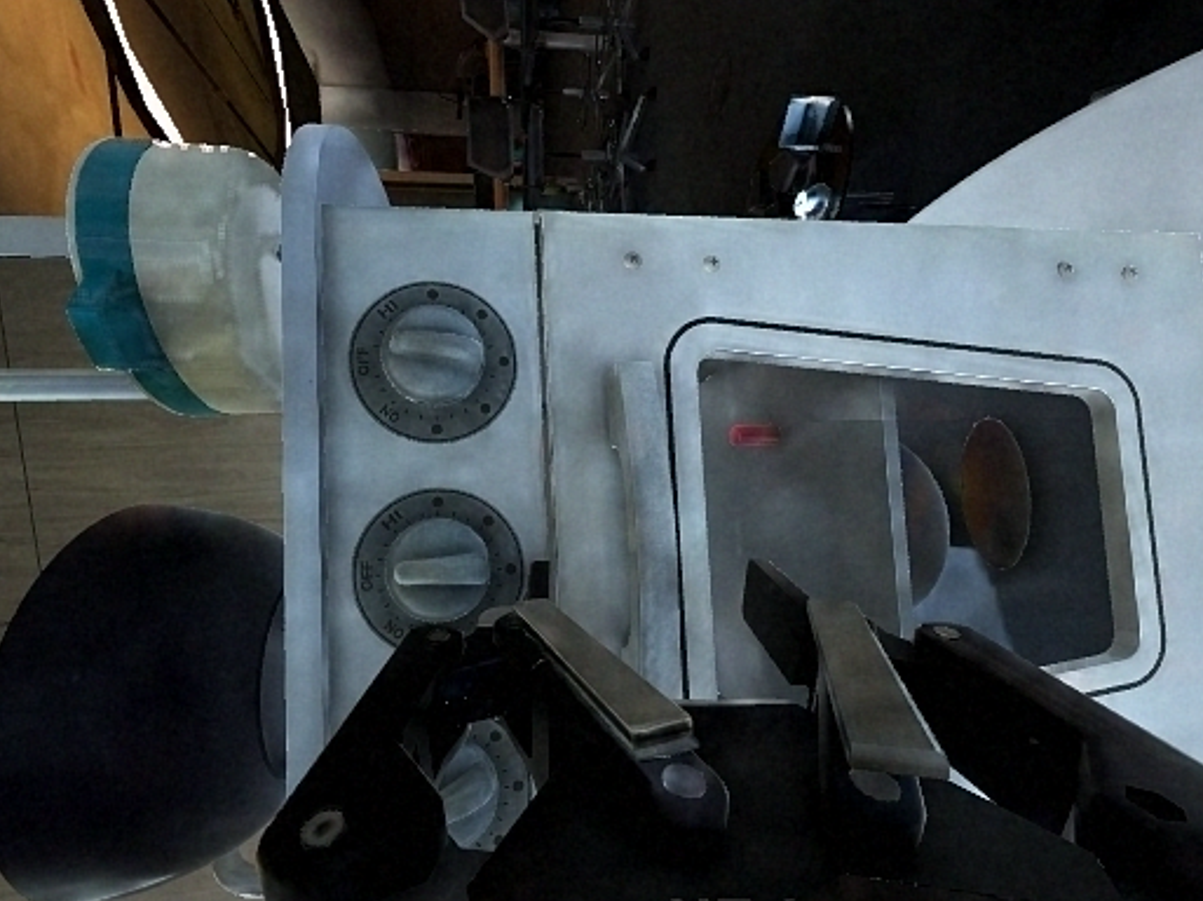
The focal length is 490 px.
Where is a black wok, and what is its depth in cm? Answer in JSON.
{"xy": [106, 737], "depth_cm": 16.0}
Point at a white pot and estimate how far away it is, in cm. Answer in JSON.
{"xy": [188, 224], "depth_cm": 19.0}
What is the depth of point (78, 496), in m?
1.40
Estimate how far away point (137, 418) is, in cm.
139.1
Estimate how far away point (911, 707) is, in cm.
7.1
